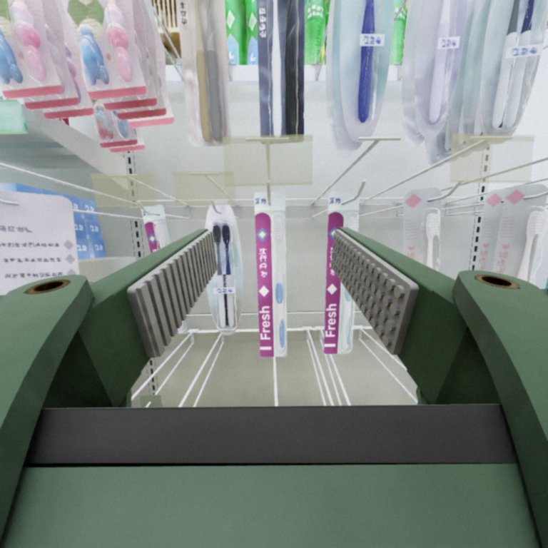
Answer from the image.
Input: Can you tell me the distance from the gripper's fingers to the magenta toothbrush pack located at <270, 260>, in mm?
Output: 181
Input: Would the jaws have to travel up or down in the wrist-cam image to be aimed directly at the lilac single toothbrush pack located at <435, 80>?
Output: up
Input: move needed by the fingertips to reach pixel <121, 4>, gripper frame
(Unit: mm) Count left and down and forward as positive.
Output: (177, -225, 235)
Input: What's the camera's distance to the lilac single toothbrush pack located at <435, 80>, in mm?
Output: 251
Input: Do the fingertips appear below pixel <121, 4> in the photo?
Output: yes
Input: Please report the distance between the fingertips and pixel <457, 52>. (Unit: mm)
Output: 363
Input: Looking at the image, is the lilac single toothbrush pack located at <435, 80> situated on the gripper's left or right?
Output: right
